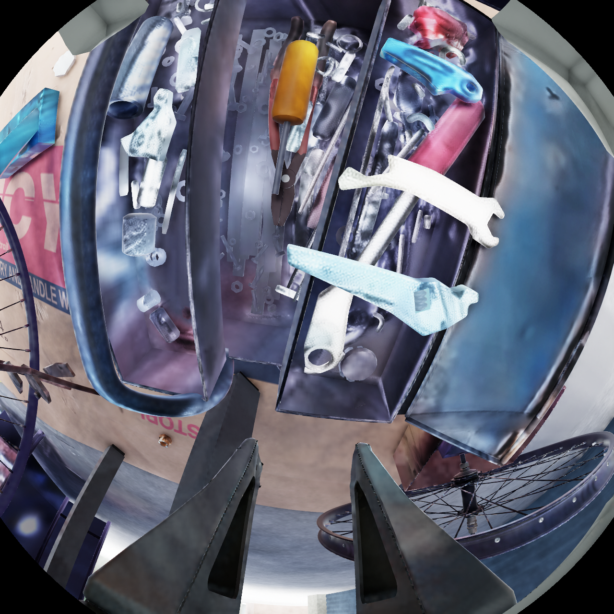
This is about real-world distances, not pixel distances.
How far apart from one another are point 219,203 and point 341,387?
0.186 meters

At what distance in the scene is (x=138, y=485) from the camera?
0.528 m

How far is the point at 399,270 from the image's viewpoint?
0.177 metres

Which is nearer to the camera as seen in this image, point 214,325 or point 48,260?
point 214,325

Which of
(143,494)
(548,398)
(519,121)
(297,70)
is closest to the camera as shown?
(519,121)

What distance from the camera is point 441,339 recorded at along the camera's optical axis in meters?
0.175

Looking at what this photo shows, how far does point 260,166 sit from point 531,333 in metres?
0.268

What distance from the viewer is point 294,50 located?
0.144 meters

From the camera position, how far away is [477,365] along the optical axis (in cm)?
16.2

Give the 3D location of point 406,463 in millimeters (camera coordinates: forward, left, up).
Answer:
(364, -172, -270)

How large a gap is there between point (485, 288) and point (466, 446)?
13.9cm

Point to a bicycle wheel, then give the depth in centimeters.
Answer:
(465, 478), 28.8 centimeters

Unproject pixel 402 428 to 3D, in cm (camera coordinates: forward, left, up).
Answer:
(39.3, -16.7, -21.2)

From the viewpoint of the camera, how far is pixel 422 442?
1.081 feet

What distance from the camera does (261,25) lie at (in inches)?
6.46

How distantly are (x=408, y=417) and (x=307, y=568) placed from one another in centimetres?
157.2

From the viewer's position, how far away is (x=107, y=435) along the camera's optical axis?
1.381 ft

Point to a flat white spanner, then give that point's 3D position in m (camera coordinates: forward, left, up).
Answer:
(433, 187), at (0.122, -0.071, 0.067)

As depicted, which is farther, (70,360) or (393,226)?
(70,360)

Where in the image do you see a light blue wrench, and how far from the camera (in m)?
[429,306], 0.145 m
